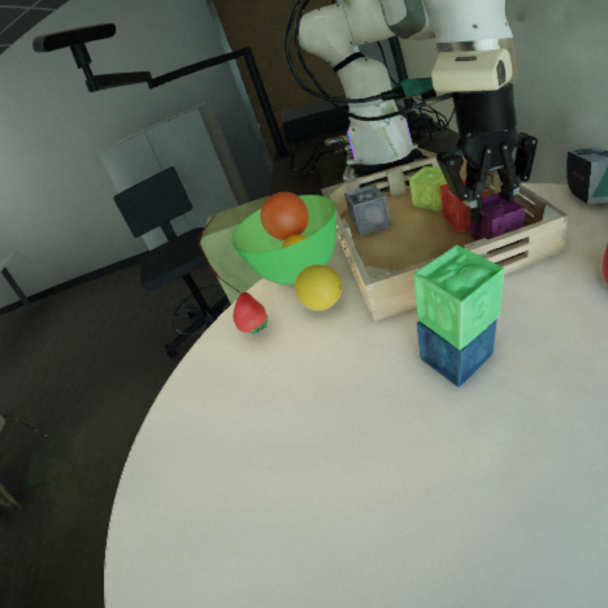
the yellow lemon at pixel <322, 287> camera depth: 16.0 inches
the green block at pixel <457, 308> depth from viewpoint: 9.6 inches
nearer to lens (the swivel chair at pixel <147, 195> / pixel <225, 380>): Pixel <225, 380>
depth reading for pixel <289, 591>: 8.2 inches
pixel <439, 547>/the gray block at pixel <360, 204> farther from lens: The gray block at pixel <360, 204>
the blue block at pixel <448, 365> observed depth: 12.0 inches
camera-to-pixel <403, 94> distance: 14.7 inches
